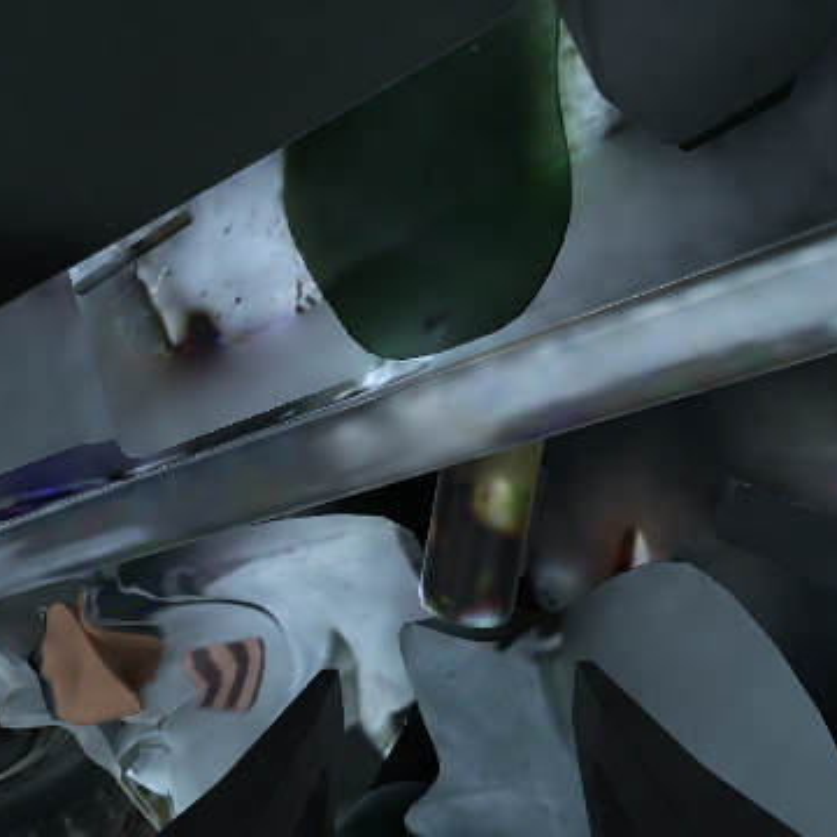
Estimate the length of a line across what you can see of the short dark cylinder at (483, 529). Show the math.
True size: about 2.2 cm
Endpoints: (430, 519), (524, 537)
Apparent size = sqrt((524 - 430)^2 + (537 - 519)^2) = 96 px
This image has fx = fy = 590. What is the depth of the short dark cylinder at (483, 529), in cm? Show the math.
Depth = focal length * true size / apparent size = 590 * 2.2 / 96 = 13.5 cm
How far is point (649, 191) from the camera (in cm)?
18.5
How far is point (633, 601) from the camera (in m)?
0.134
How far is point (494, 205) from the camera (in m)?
0.200
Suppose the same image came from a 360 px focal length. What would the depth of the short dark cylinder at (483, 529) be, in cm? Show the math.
Depth = focal length * true size / apparent size = 360 * 2.2 / 96 = 8.3 cm
